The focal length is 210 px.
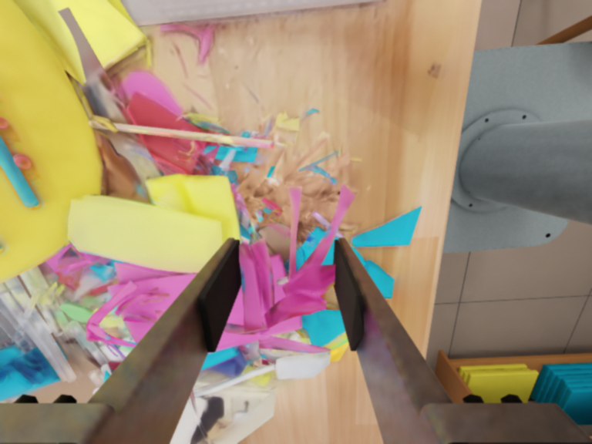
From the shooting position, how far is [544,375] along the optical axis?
114.0cm

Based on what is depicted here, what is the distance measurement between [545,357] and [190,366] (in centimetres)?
186.4

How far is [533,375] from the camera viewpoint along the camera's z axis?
1098mm

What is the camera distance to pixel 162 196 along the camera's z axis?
0.18 meters

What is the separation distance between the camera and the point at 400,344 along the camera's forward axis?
0.194 ft

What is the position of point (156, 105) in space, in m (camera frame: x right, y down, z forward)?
(-0.115, -0.095, 0.176)

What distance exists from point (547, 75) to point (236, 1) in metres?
0.73

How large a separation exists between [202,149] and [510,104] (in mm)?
710

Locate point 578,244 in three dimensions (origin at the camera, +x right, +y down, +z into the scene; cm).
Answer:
(133.0, 10.7, 100.9)

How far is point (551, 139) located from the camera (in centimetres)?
36.7

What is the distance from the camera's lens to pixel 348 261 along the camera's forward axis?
10.4 centimetres

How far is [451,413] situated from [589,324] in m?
1.99

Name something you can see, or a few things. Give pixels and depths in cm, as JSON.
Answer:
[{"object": "pink fringe", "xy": [306, 290], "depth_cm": 12.1}, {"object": "pale yellow slab", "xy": [94, 230], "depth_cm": 16.7}]

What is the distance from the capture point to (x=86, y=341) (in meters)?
0.25

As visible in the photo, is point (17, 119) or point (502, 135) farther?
point (502, 135)

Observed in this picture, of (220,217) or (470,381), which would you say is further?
(470,381)

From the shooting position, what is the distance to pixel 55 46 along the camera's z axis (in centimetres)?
15.9
